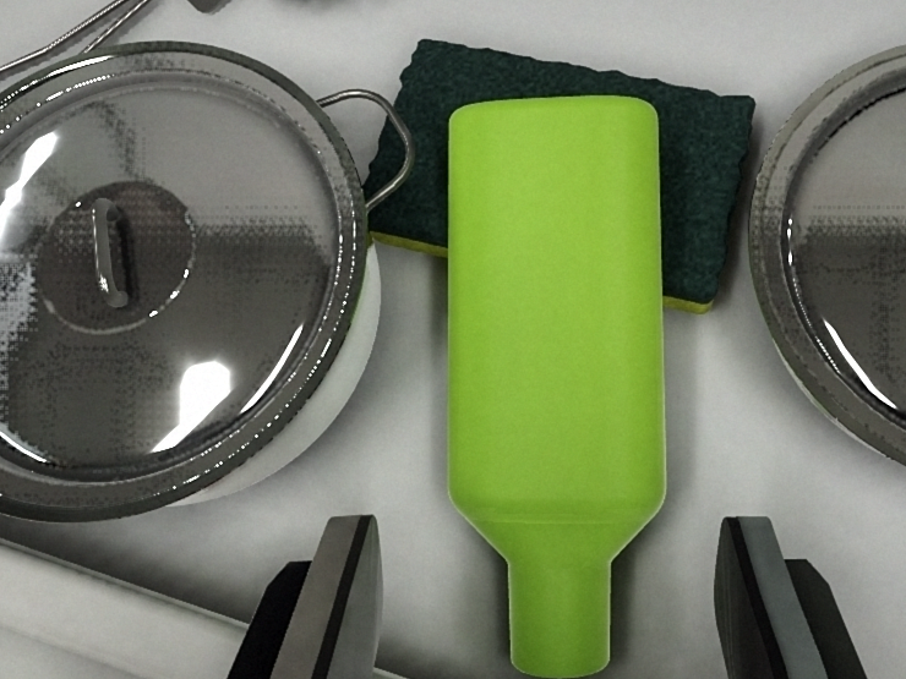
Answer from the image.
width of the green bottle located at x=552, y=214 in scene: 4.1 cm
camera-to-round lidded cookware located at x=108, y=195 distance: 17.4 cm
the green bottle located at x=552, y=214 depth value: 16.2 cm
the small pan located at x=822, y=401 depth from viewpoint: 16.5 cm
